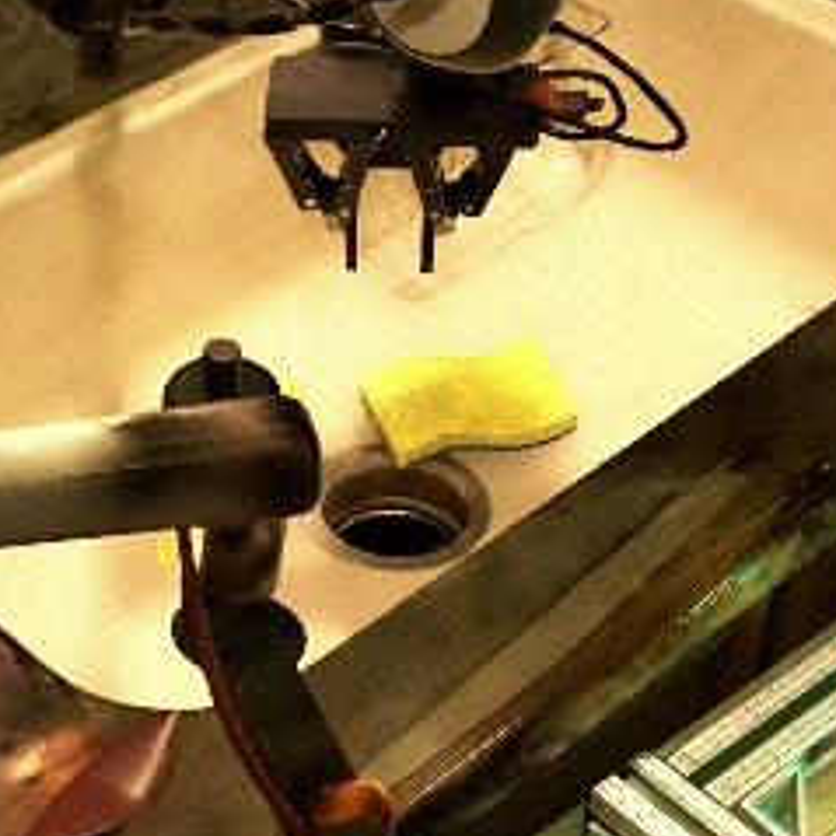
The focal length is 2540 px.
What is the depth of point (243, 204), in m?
1.580
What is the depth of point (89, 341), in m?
1.534
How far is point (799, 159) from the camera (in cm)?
161.4
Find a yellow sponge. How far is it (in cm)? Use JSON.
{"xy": [473, 390], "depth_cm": 155.7}
